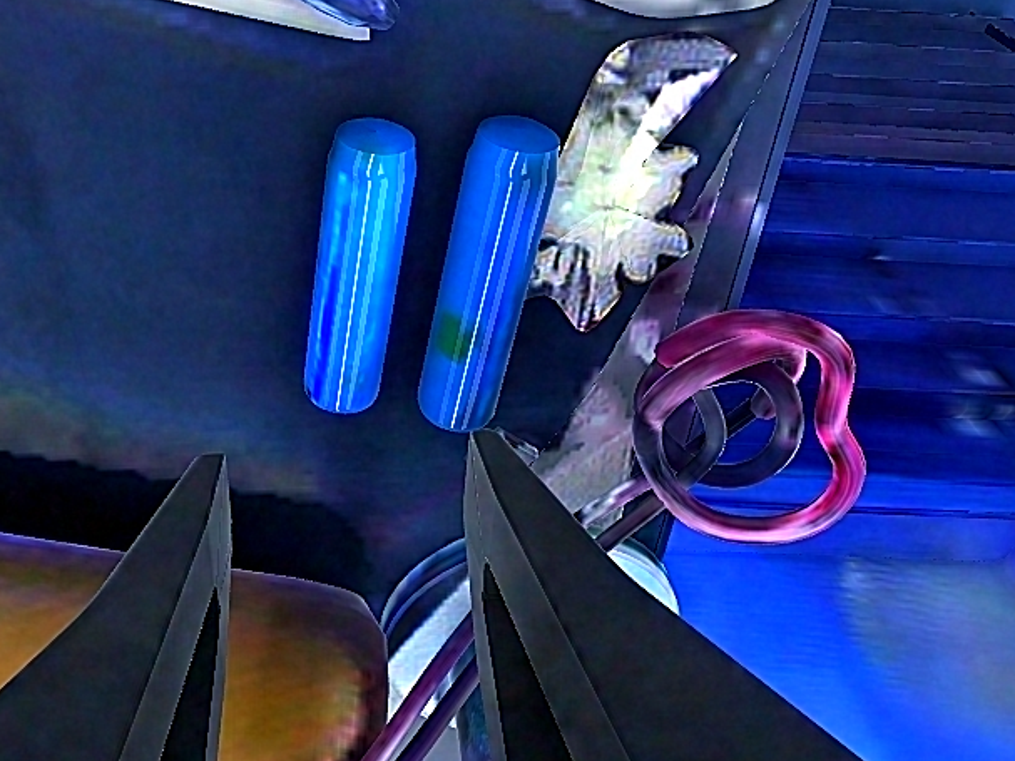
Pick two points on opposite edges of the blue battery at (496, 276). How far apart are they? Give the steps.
True size ≈ 1.4 cm
Edges: (444, 263), (528, 284)
Size in the image = √((528 − 444)² + (284 − 263)²) = 87 px
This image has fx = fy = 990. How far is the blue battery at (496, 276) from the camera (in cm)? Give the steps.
Distance from the camera = focal length × true size ÷ size in the image = 990 × 1.4 ÷ 87 = 15.9 cm
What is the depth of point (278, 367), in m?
0.185
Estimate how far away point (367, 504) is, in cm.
20.6
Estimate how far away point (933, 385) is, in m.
0.461
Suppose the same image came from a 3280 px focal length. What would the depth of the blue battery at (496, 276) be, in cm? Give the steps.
Distance from the camera = focal length × true size ÷ size in the image = 3280 × 1.4 ÷ 87 = 52.8 cm
